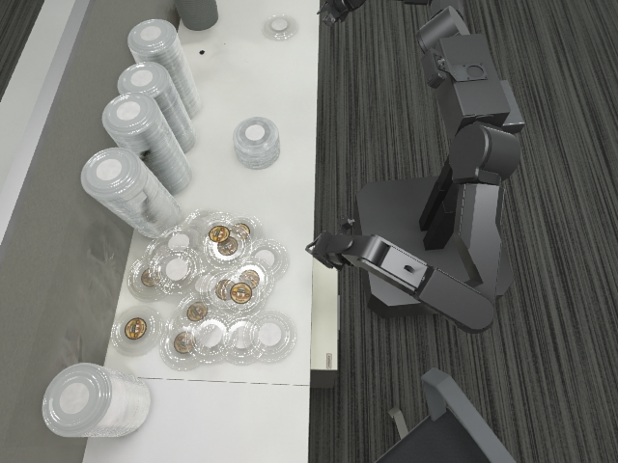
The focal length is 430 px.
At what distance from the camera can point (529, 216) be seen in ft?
7.149

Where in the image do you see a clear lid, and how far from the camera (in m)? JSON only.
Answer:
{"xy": [194, 326], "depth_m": 1.202}

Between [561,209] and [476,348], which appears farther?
[561,209]

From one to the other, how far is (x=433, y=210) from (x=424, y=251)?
21.6 cm

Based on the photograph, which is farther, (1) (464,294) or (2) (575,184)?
(2) (575,184)

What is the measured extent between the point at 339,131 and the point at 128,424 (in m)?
1.856

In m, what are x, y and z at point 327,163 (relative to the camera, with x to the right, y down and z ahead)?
(0.104, -0.378, 2.366)

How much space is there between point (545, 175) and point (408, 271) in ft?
5.613

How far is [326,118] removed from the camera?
2504 millimetres

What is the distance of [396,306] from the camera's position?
1.775m

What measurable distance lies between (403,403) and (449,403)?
0.618 m

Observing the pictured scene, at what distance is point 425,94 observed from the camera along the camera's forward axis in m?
2.554

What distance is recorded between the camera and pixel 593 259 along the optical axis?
206.6 centimetres

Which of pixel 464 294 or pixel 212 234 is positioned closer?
pixel 464 294

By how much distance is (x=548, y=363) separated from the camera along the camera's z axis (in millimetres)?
1870

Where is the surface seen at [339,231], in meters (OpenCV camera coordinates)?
(0.081, 0.001, 1.129)

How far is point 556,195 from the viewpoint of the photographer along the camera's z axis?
222.6 centimetres

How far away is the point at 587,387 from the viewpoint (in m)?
1.822
